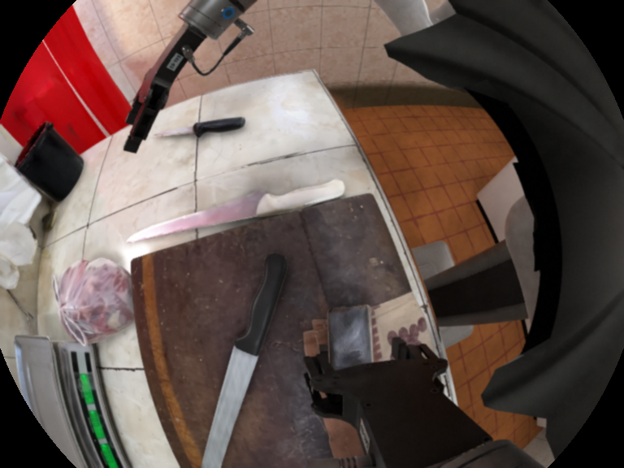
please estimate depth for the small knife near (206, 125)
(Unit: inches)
~16.5 in

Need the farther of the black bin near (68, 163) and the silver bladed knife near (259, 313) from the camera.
the black bin

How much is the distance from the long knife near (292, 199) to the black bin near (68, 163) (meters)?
~0.664 m

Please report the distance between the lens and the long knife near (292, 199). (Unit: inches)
~13.7 in

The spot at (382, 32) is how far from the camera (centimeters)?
~109.5 cm

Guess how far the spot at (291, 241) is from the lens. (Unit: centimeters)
~30.6 cm

